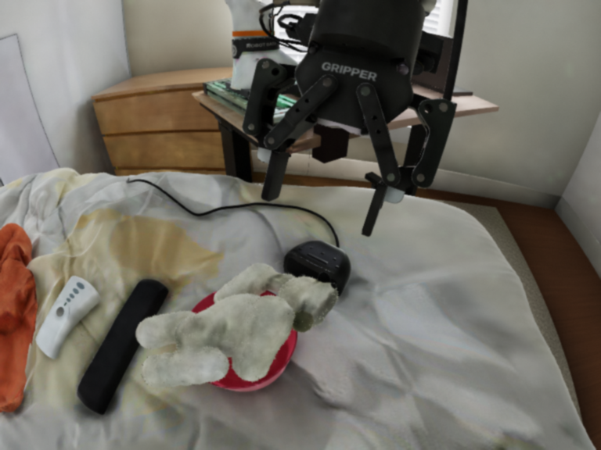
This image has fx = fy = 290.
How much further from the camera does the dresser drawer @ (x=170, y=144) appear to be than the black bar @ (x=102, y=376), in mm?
1147 mm
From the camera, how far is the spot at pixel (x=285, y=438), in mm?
223 mm
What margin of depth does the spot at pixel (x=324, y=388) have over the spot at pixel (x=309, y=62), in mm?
101 mm
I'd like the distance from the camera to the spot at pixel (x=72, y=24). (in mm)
948 mm
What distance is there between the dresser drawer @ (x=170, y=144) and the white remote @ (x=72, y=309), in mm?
1298 mm
